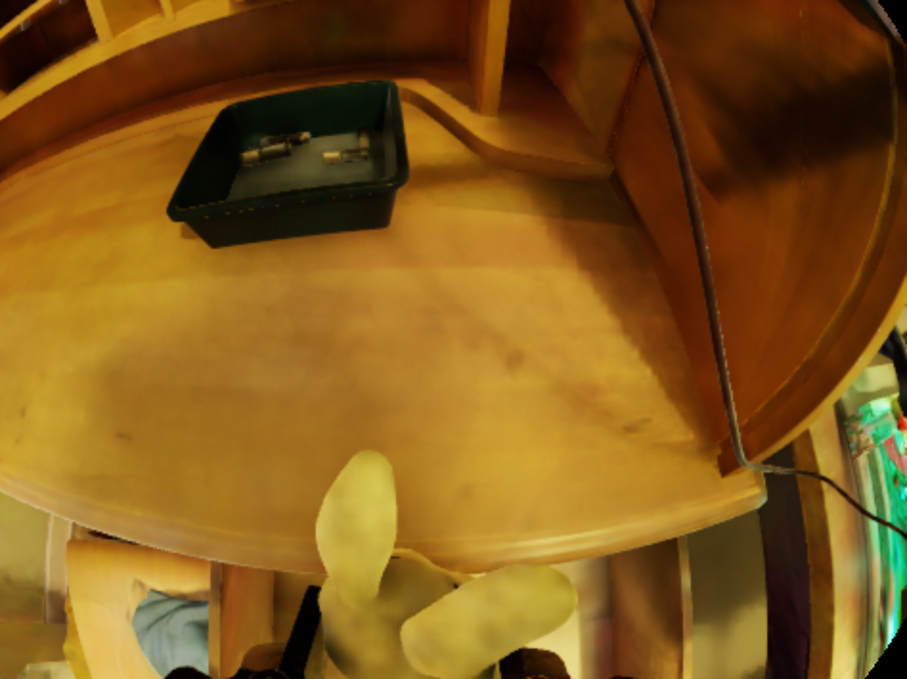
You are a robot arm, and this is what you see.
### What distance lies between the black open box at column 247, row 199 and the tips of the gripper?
About 233 mm.

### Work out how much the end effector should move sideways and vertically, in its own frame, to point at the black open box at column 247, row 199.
Left by 104 mm, then up by 160 mm.

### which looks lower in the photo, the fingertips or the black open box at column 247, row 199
The fingertips.

